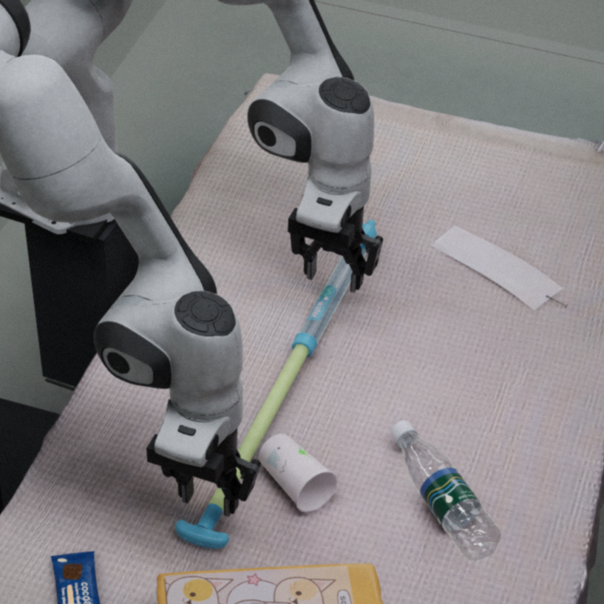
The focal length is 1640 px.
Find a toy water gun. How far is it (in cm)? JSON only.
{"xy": [323, 315], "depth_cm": 240.0}
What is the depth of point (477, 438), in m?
2.285
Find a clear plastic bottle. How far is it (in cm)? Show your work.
Location: (458, 520)
Edge pixels: (428, 507), (464, 481)
Size in pixels = sqrt((464 - 428)^2 + (507 - 481)^2) = 44 px
True size: about 5.8 cm
Depth = focal length * true size / size in pixels = 1640 * 5.8 / 44 = 216.2 cm
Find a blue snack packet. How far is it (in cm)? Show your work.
Location: (83, 594)
Edge pixels: (57, 593), (97, 588)
Size in pixels = sqrt((97 - 57)^2 + (593 - 588)^2) = 40 px
True size: about 5.0 cm
Depth = focal length * true size / size in pixels = 1640 * 5.0 / 40 = 205.0 cm
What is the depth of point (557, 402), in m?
2.342
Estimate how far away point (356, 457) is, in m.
2.249
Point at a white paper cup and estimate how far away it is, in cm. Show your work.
Location: (311, 483)
Edge pixels: (266, 441), (327, 501)
Size in pixels = sqrt((327 - 266)^2 + (501 - 441)^2) = 86 px
True size: about 11.5 cm
Depth = focal length * true size / size in pixels = 1640 * 11.5 / 86 = 219.3 cm
